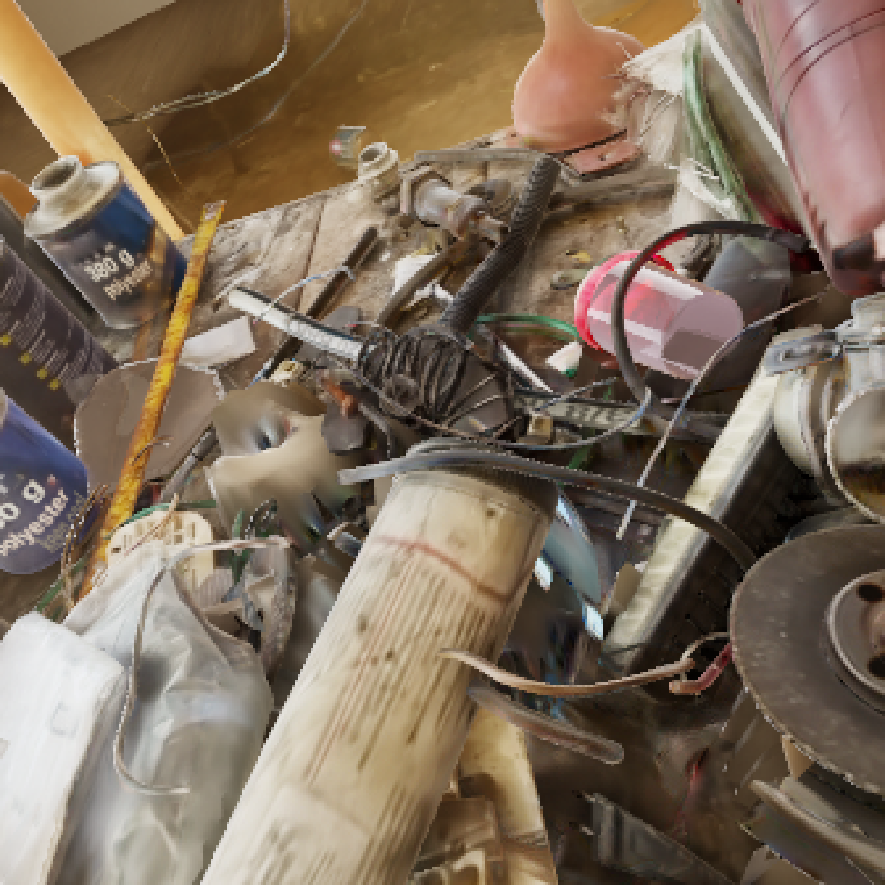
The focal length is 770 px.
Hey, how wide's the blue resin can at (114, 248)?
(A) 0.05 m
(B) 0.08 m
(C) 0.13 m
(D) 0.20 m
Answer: (B)
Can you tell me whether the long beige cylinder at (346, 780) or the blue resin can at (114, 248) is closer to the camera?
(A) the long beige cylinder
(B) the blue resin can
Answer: (A)
